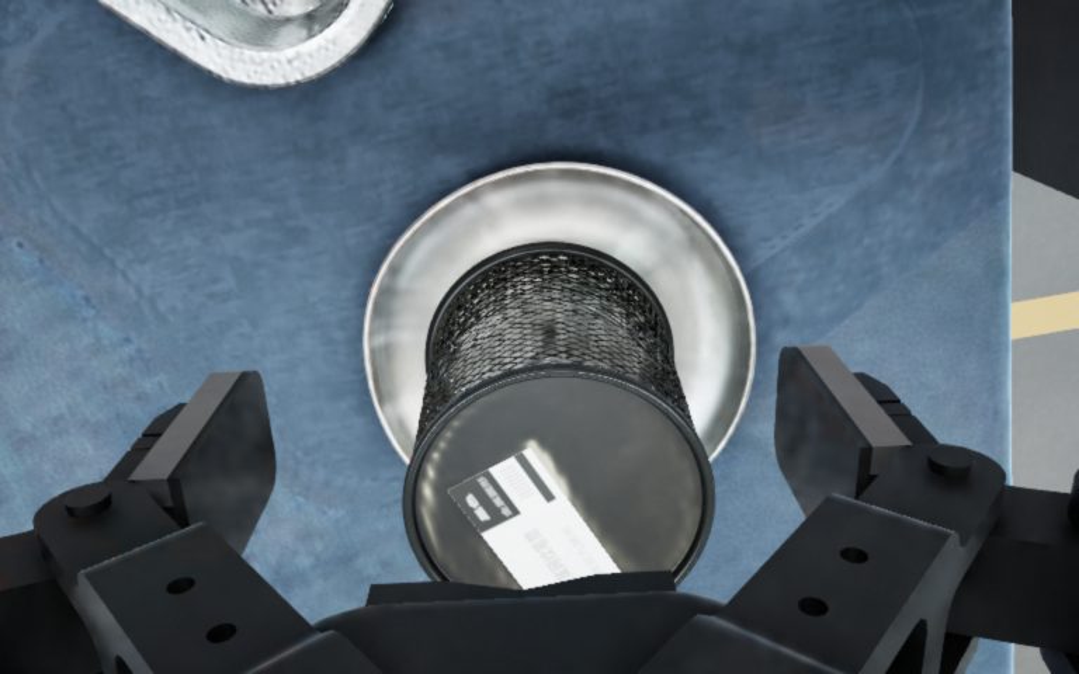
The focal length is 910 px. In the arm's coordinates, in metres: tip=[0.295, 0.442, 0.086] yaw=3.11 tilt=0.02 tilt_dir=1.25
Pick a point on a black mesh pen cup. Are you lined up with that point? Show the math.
Black mesh pen cup: pixel (526, 492)
Spot straight below the gripper: (523, 187)
Error right in the picture ≈ -0.002 m
Error up in the picture ≈ -0.058 m
Picture right, in the arm's axes = (cos(yaw), sin(yaw)) = (cos(3.11), sin(3.11)) = (-1.000, 0.032)
Picture up, in the arm's axes = (-sin(yaw), cos(yaw)) = (-0.032, -1.000)
Move = error right × picture right + error up × picture up = -0.002 × (-1.000, 0.032) + (-0.058) × (-0.032, -1.000) = (0.004, 0.058) m
Target = tip + move = (0.295, 0.442) + (0.004, 0.058) = (0.299, 0.500) m
Distance to move = √(0.004² + 0.058²) = 0.058 m
Lined up (within 0.02 m)? 0.058 ≥ 0.02, so no
